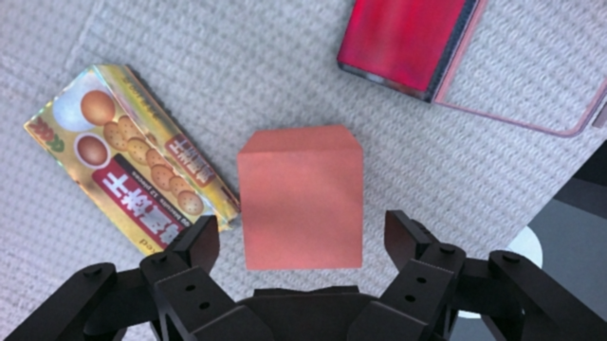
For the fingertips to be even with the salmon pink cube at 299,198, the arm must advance 1.6 centimetres.
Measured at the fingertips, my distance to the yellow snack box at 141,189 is 13.6 centimetres.
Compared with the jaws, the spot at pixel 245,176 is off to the left.
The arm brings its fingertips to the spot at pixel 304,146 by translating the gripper 0.2 centimetres right, 3.8 centimetres up and 2.5 centimetres forward.
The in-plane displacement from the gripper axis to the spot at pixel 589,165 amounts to 37.0 centimetres right and 1.6 centimetres down.
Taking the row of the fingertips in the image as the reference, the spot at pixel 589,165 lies above it.
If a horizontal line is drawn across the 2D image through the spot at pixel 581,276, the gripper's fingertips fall above it.
